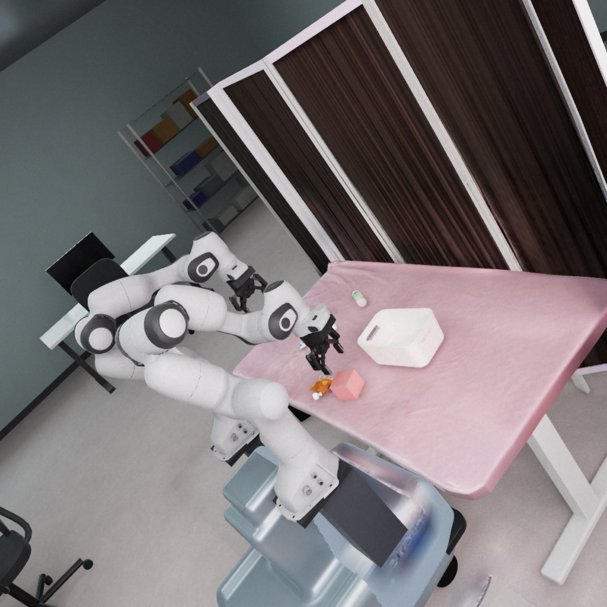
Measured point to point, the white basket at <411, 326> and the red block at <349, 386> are 0.29 m apart.
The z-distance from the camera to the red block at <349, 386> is 1.78 m.
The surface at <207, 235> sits 1.87 m from the camera.
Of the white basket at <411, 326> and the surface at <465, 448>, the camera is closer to the surface at <465, 448>.
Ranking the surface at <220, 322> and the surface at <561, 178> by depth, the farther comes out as the surface at <561, 178>.
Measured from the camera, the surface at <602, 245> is 1.76 m away.
